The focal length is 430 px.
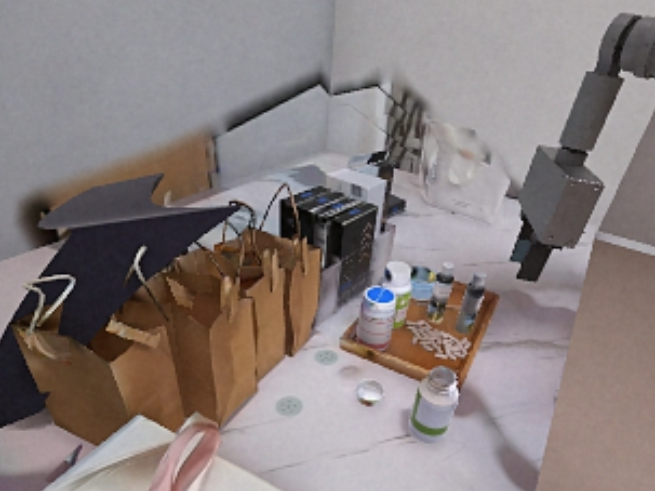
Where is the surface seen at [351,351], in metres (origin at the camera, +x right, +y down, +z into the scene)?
(0.040, 0.176, 0.636)

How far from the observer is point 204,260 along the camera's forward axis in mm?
599

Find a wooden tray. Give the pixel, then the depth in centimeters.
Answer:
(411, 357), 62.9 centimeters

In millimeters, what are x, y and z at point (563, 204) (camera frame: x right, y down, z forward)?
(283, -36, 508)

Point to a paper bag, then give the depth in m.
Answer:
(111, 396), 0.426 m

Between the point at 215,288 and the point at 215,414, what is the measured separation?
5.91 inches

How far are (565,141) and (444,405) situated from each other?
35.6 cm

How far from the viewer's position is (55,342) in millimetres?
430

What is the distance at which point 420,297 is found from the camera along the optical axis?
30.25 inches

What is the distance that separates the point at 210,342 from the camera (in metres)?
0.445

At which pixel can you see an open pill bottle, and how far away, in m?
(437, 418), 0.469 m

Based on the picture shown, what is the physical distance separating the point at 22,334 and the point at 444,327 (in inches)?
22.42

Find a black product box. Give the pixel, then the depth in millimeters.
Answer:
[364, 221], 714 millimeters

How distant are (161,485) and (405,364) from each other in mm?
372

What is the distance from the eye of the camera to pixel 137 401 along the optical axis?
43.1 centimetres

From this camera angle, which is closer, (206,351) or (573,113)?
(206,351)

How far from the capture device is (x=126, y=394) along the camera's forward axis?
1.356ft

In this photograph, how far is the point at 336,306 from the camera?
72.6 cm

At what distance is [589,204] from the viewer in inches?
19.78
